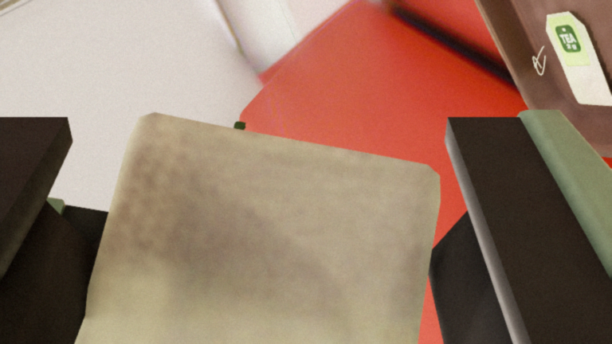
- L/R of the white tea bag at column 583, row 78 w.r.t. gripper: right
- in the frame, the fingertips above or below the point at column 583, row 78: below
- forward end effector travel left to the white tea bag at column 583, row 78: 30.2 cm
